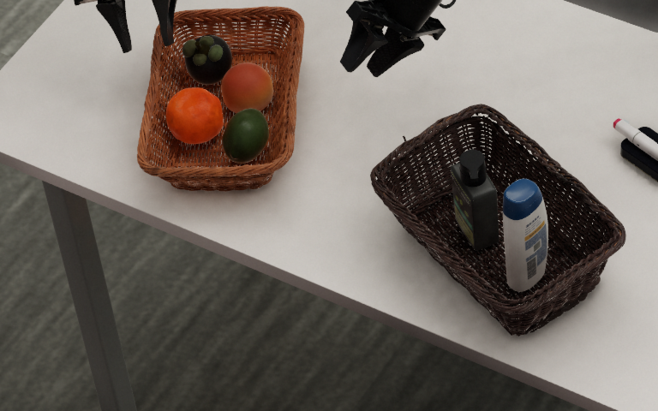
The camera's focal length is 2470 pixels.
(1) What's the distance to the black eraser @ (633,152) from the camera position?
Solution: approx. 3.12 m
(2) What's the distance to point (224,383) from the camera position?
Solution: approx. 3.90 m
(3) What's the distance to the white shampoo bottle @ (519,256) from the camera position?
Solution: approx. 2.94 m
